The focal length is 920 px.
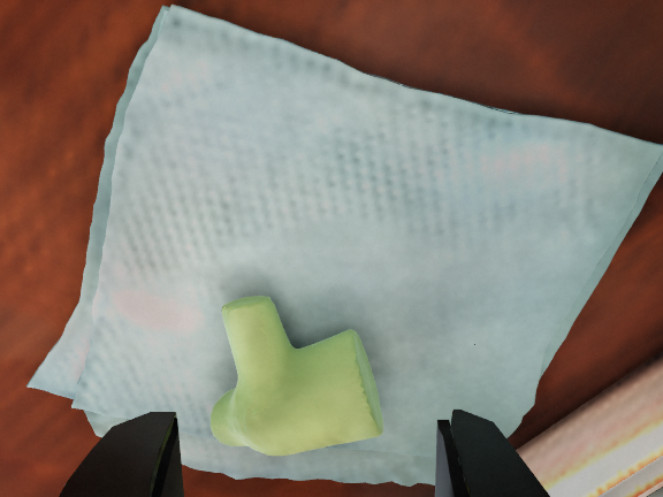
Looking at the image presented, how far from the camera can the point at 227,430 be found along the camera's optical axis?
0.21m

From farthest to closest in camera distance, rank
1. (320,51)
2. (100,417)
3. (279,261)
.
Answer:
(100,417), (279,261), (320,51)

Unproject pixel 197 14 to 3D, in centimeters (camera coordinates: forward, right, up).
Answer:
(16.8, -2.4, 4.3)

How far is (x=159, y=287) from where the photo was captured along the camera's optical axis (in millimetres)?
203

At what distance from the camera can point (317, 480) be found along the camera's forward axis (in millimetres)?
247

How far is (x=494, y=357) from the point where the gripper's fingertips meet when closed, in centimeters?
5.3

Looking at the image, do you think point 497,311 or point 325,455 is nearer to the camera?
point 497,311

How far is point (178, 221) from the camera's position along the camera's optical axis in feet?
0.63

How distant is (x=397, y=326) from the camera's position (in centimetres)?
21.0

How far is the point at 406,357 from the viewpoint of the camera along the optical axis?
0.22 meters

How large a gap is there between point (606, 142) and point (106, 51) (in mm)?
100

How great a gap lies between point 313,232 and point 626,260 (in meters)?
0.07

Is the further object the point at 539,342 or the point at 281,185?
the point at 539,342

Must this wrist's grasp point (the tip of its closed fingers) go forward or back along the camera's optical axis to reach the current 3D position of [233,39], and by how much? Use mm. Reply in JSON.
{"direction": "back", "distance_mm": 19}

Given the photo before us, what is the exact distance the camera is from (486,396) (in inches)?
8.79

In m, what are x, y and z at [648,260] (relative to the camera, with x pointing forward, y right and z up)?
(0.206, 0.071, -0.003)

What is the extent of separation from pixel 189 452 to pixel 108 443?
0.07 metres

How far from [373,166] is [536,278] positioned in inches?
1.84

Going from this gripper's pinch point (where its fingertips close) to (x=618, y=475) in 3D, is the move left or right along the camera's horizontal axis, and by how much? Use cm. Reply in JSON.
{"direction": "right", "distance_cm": 6.9}

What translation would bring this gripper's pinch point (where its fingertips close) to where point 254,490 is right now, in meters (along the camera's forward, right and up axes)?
(0.059, -0.016, -0.022)

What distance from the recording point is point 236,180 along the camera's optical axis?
0.19m

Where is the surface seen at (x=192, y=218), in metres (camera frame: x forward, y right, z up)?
(0.193, -0.029, 0.006)

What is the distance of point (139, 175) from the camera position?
0.613ft

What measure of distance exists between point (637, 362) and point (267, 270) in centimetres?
9.4

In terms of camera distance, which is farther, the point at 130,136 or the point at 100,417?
the point at 100,417

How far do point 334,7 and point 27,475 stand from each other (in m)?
0.15

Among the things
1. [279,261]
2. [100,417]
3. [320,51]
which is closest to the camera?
[320,51]
